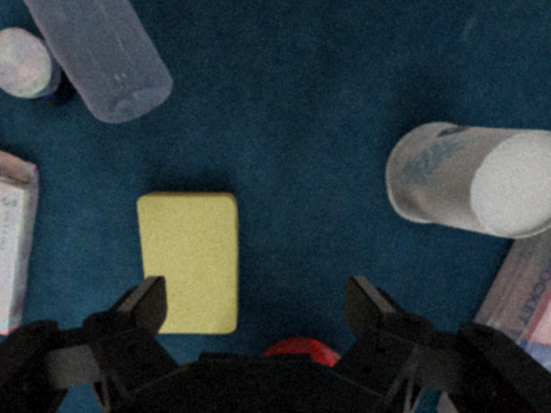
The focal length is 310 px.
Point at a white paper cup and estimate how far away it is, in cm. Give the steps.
Pixel: (483, 178)
Edges: (478, 232), (487, 128)
Size in pixels = √((487 - 478)² + (232 - 128)²) = 104 px
True size ≈ 5.7 cm
Distance from the camera = focal length × true size / size in pixels = 310 × 5.7 / 104 = 17.0 cm
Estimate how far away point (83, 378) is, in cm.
9.8
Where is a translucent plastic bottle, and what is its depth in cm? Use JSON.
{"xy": [116, 82], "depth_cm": 17.1}
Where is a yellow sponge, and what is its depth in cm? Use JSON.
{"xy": [188, 227], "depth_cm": 22.1}
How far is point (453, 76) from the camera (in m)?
0.217
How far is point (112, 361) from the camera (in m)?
0.072
